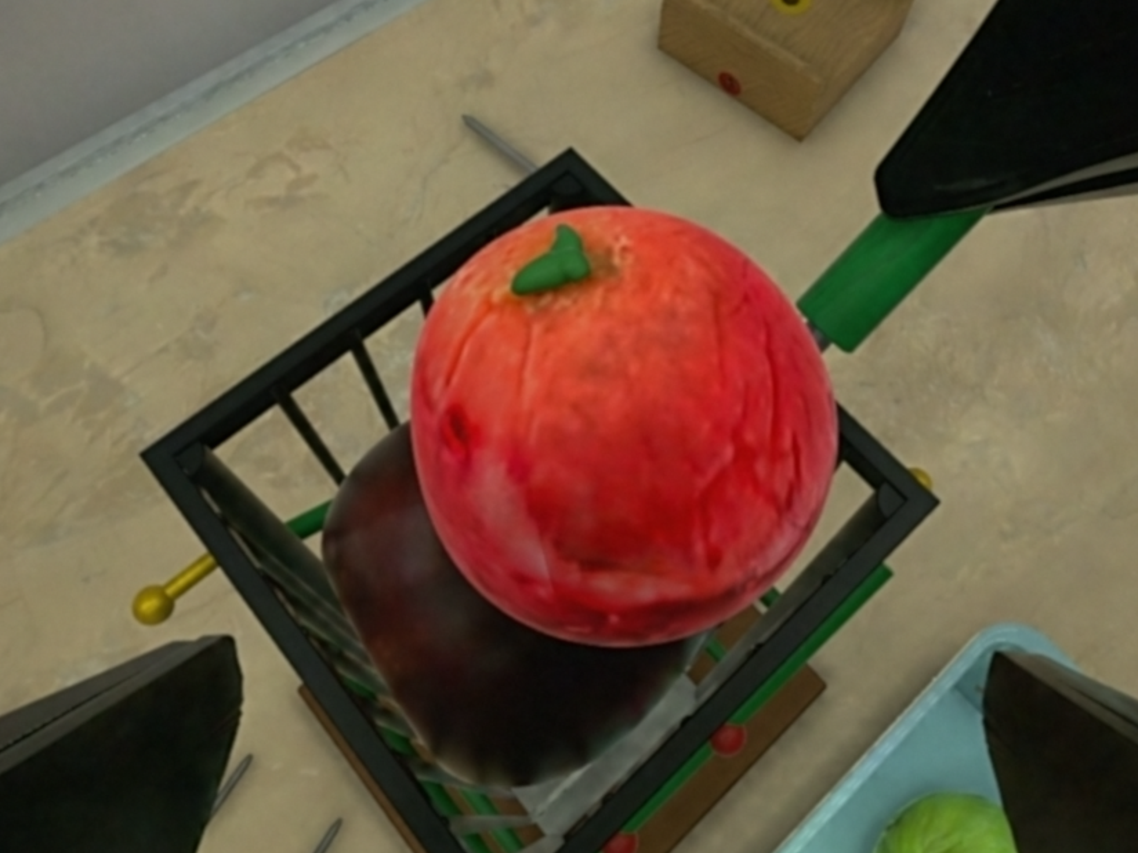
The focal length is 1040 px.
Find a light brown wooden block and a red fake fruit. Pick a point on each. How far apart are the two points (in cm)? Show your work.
Light brown wooden block: at (815, 18), depth ~ 59.8 cm
Red fake fruit: at (642, 485), depth ~ 13.2 cm
Offset across the image ~ 21.0 cm
Depth offset = 59.8 - 13.2 = 46.6 cm
Straight-line distance = sqrt(offset across the image**2 + depth offset**2) = sqrt(21.0**2 + 46.6**2) = 51.1 cm
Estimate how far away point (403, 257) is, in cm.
56.1
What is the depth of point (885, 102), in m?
0.622
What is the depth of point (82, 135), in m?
0.603
